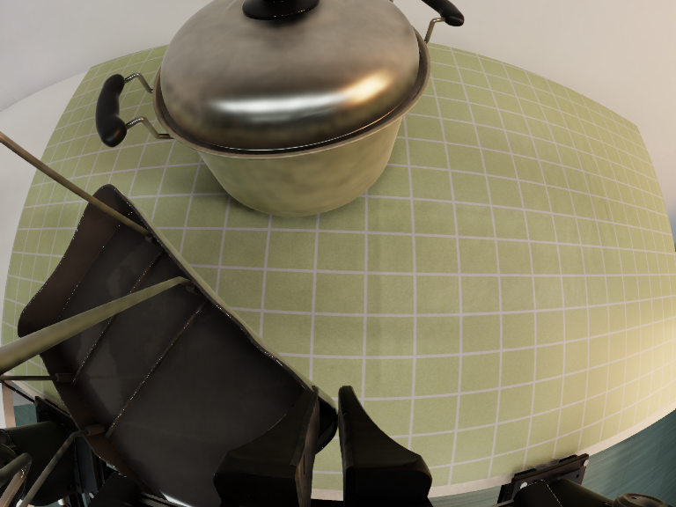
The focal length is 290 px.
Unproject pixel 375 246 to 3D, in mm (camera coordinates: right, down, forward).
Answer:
(36, -6, 278)

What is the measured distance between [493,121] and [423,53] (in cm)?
19.5

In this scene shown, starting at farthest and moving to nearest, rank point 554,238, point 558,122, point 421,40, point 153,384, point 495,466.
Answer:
point 558,122 → point 554,238 → point 495,466 → point 421,40 → point 153,384

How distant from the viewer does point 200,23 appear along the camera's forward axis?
0.148 meters

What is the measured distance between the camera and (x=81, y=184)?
29.4 cm

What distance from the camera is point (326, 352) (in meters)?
0.253

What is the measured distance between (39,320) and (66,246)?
0.673 feet

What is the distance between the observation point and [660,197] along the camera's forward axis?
31.7cm

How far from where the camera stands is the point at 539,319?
10.29 inches

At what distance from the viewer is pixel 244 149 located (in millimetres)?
162

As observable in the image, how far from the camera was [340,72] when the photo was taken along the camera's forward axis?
13.9 cm

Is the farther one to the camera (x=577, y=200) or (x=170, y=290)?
(x=577, y=200)

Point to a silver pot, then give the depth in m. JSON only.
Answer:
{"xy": [320, 175], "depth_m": 0.206}

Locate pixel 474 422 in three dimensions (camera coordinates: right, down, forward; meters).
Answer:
(0.137, 0.169, 0.235)

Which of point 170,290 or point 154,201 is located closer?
point 170,290

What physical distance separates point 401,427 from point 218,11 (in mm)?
380

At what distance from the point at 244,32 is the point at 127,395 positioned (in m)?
0.239

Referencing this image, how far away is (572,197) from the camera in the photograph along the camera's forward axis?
30.1cm
